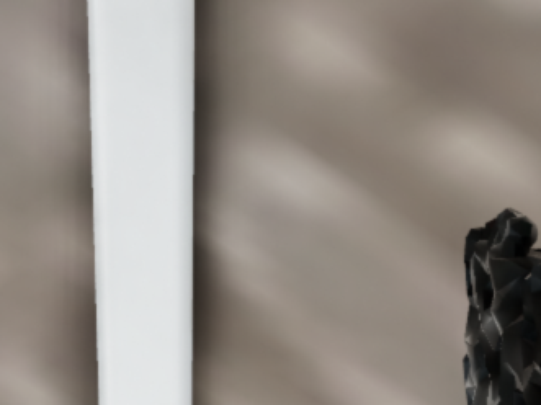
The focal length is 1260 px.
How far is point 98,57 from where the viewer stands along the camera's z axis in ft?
0.390

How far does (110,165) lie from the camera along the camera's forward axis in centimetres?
12.3

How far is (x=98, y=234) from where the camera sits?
127 mm

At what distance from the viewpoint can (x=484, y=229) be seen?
0.272 ft

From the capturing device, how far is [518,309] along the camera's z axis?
0.076m

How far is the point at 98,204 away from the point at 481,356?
53 mm

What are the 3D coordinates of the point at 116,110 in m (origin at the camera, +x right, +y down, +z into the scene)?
(-0.015, -0.009, 0.121)

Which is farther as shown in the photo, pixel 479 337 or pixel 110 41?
pixel 110 41

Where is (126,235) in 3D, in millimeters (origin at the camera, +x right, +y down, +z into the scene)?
(-14, 3, 127)

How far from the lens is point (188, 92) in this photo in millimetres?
121

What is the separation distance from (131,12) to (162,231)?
2.3 centimetres

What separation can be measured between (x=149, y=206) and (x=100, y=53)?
0.054 ft

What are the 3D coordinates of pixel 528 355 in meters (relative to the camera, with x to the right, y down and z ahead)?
(0.015, 0.009, 0.073)

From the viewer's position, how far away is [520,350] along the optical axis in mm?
74

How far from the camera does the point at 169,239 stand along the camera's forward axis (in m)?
0.127

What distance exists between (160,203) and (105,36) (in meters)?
0.018

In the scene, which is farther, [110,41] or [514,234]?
[110,41]

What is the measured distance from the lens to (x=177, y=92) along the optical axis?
0.395 ft

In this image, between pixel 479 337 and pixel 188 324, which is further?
pixel 188 324
